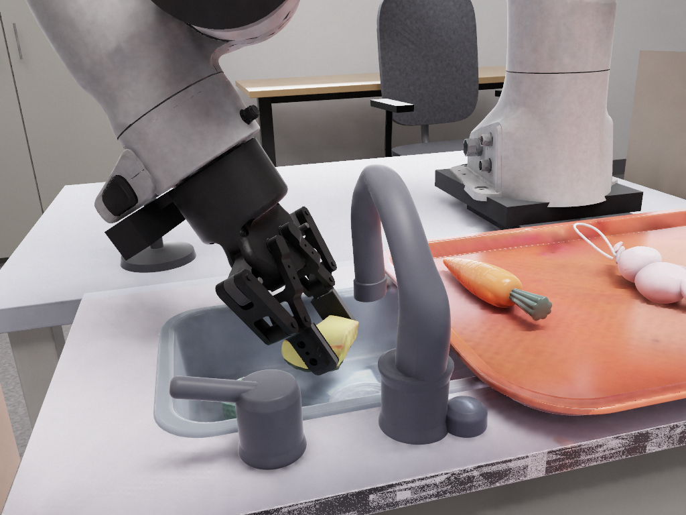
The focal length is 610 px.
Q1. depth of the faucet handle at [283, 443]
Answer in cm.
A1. It's 32.5 centimetres away.

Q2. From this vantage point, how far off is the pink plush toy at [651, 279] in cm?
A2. Roughly 48.3 centimetres from the viewpoint.

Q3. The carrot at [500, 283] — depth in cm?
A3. The camera is 47.4 centimetres from the carrot at [500, 283].

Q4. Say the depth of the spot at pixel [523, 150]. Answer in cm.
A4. It's roughly 67.1 centimetres from the lens.

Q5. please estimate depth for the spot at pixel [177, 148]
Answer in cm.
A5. Close to 39.4 centimetres.

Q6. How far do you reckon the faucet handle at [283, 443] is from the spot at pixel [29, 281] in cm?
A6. Somewhere around 41.2 centimetres.

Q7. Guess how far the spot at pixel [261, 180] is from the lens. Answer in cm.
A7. Looks like 42.0 centimetres.

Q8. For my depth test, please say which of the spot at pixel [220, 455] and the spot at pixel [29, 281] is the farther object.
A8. The spot at pixel [29, 281], by depth.

